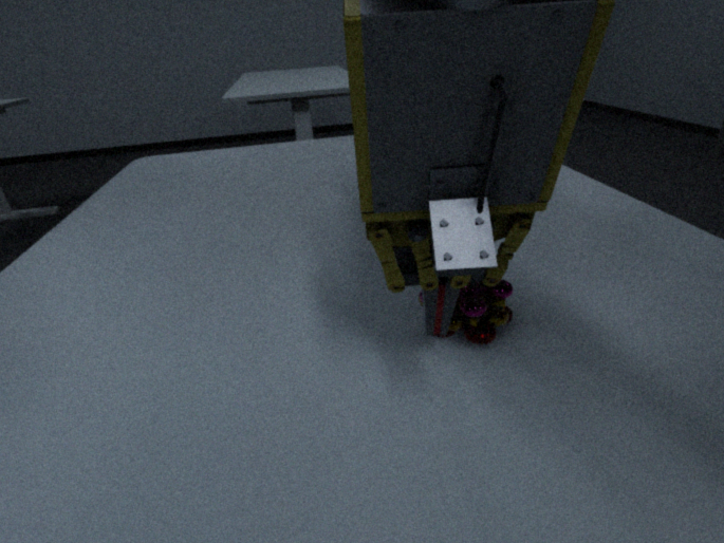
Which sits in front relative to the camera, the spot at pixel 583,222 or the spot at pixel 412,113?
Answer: the spot at pixel 412,113
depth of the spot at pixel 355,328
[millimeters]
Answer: ~372 millimeters
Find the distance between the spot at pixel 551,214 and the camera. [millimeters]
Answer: ~548 millimeters
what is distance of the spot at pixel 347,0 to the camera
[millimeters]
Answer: ~155 millimeters
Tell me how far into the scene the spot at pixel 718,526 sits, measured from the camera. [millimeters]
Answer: ~209 millimeters
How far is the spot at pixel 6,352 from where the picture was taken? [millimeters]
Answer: ~381 millimeters
